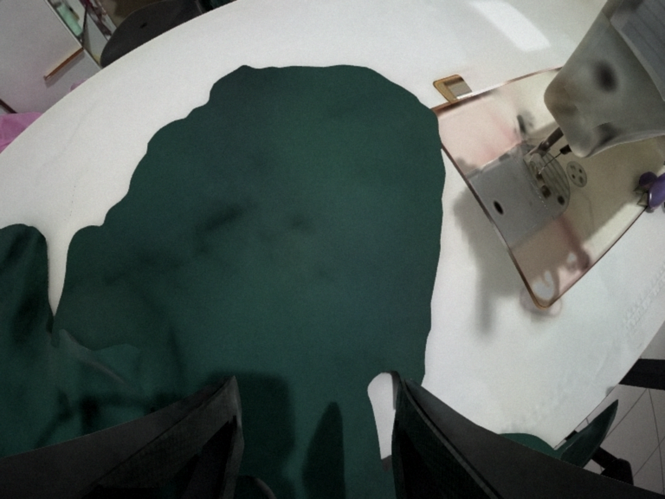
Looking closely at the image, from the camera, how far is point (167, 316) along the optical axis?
0.592ft

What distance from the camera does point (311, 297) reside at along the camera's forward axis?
0.19 meters

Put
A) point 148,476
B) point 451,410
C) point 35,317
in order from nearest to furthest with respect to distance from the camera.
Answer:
point 148,476
point 451,410
point 35,317

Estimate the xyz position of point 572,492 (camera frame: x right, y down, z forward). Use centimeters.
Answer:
(3.0, 3.1, 2.4)

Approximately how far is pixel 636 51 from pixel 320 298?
22.3 centimetres

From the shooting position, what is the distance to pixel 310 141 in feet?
0.72

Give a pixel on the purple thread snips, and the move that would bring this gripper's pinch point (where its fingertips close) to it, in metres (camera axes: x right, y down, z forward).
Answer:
(653, 184), offset (0.352, -0.114, 0.135)

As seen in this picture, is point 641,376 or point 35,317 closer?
point 35,317

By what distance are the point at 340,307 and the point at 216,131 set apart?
166 millimetres

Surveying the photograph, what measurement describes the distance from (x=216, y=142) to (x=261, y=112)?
1.66 inches

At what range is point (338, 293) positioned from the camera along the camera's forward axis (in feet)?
0.64

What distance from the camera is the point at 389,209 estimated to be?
21.1cm

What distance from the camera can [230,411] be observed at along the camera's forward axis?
0.07 metres

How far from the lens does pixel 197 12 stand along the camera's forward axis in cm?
79.7

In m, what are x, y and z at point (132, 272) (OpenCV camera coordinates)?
(-0.148, 0.017, 0.208)

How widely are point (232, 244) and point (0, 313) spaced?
8.32 inches

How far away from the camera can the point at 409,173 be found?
0.22m

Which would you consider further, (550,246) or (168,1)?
(168,1)
